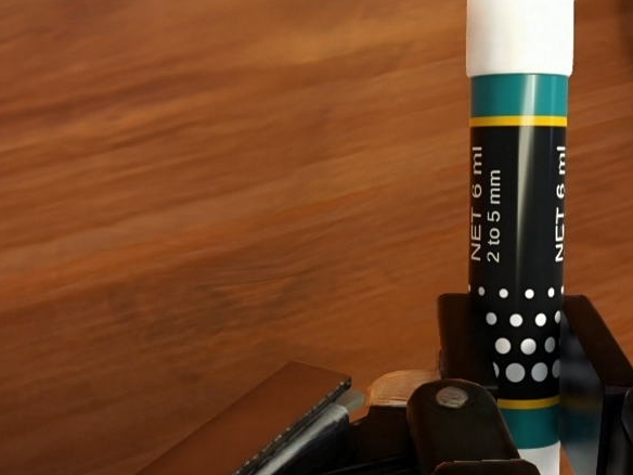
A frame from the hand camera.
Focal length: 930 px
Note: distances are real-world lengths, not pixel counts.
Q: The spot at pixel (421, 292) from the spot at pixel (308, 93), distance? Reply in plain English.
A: Straight line: 6.9 centimeters.
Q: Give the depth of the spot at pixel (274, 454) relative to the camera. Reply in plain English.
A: Depth: 11.0 centimeters.
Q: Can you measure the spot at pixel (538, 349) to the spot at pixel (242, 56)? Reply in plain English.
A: Roughly 12.3 centimeters in a straight line.
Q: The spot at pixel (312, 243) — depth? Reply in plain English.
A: About 26.3 centimeters.
